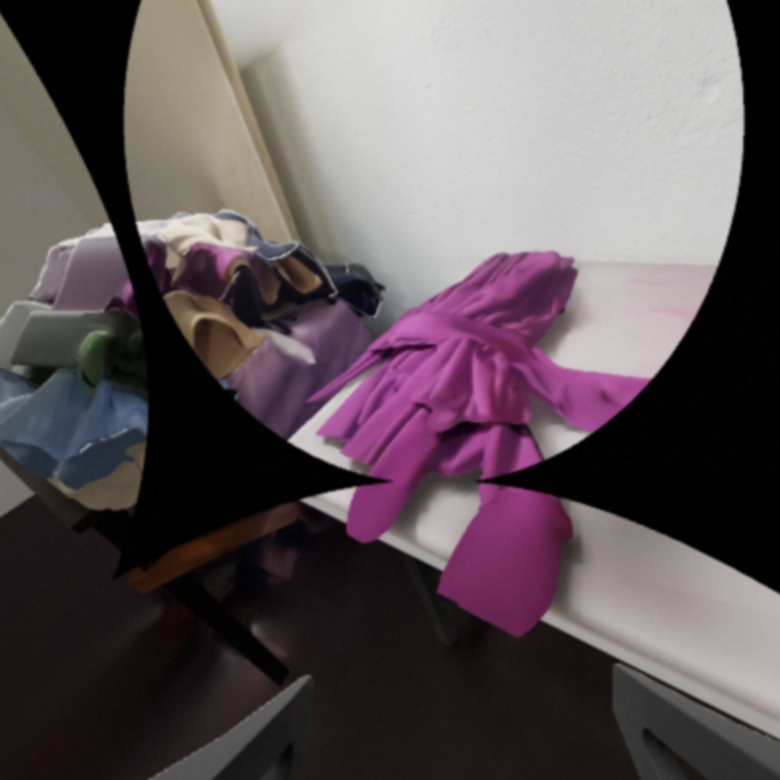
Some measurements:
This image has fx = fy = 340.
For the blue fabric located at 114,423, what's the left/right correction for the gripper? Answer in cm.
32.8 centimetres left, roughly.
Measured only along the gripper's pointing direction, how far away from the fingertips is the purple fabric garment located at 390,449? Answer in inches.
About 8.2 inches.
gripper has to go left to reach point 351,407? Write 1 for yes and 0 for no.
1
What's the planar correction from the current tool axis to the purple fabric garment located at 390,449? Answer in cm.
You'd move 4.9 centimetres left and 4.3 centimetres up.
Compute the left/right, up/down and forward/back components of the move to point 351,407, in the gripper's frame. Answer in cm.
The gripper should go 9.9 centimetres left, 8.0 centimetres up and 27.4 centimetres forward.
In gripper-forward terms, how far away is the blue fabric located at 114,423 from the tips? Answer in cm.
24.0 centimetres more.
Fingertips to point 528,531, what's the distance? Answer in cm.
approx 14.3 centimetres
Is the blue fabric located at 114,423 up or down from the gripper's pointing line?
Move the gripper up.
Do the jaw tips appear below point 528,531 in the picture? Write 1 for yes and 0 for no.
1.
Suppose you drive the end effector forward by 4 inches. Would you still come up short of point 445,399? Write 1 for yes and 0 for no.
1
